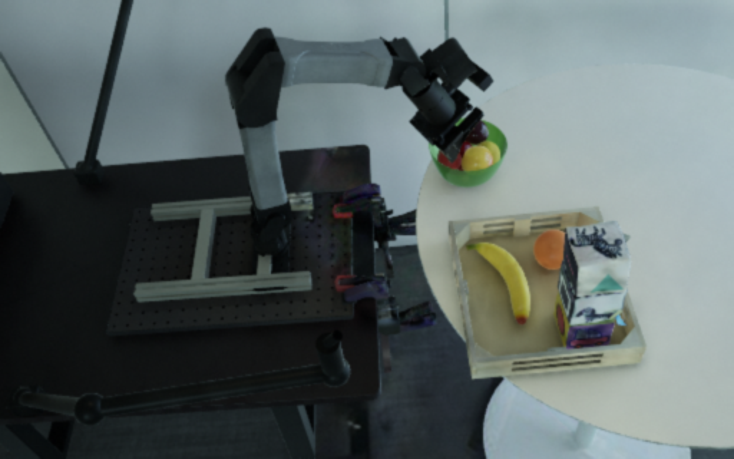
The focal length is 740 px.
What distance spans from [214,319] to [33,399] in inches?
13.25

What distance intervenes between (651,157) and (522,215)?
0.346m

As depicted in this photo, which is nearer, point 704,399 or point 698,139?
point 704,399

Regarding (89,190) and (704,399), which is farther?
(89,190)

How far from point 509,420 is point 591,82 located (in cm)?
111.7

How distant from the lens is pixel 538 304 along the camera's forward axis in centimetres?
130.9

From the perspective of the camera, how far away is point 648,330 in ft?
4.146

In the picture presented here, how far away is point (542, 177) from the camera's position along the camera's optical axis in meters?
1.504

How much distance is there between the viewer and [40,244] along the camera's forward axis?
152.9cm

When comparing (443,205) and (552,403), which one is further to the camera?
(443,205)

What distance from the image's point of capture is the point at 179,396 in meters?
0.863

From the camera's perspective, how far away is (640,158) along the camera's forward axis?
151.3cm

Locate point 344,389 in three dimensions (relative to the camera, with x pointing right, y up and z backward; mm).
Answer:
(-38, -273, -1262)

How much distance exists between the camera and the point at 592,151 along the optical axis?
153.7 centimetres

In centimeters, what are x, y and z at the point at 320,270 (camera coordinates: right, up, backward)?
(-8.9, -7.8, -141.0)

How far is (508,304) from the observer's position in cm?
131.4

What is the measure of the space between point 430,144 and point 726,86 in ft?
2.330
